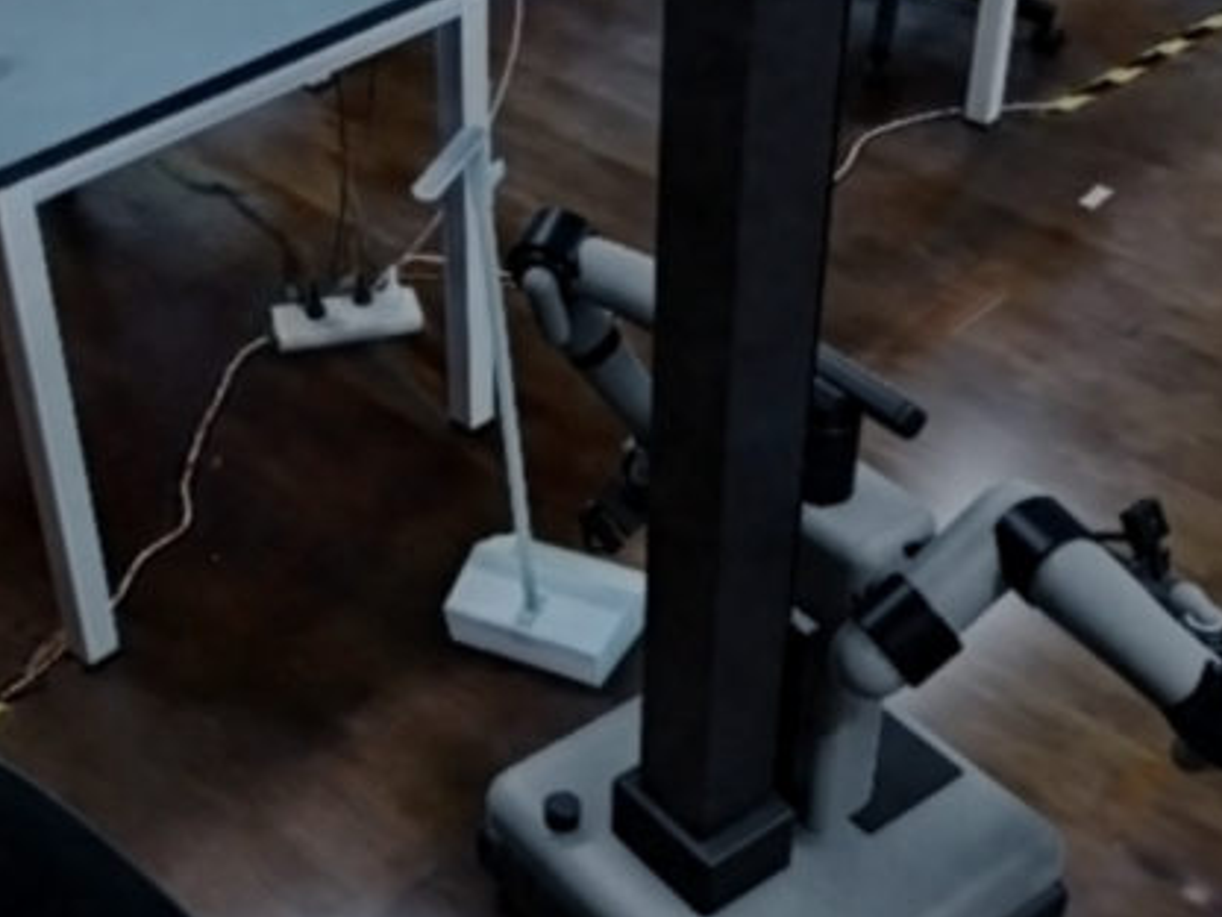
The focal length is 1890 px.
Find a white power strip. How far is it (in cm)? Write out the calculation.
Pixel: (327, 324)
Opposite edges: (270, 318), (417, 297)
Span in the image = √((417 - 270)² + (318 - 297)²) = 148 px
True span ≈ 25.0 cm
Depth = focal length · true span / span in the image = 1890 · 25.0 / 148 = 319.3 cm
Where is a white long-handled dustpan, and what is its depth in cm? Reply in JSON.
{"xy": [597, 618], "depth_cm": 249.0}
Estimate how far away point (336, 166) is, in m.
3.652
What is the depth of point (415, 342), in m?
3.163
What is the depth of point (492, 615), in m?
2.516
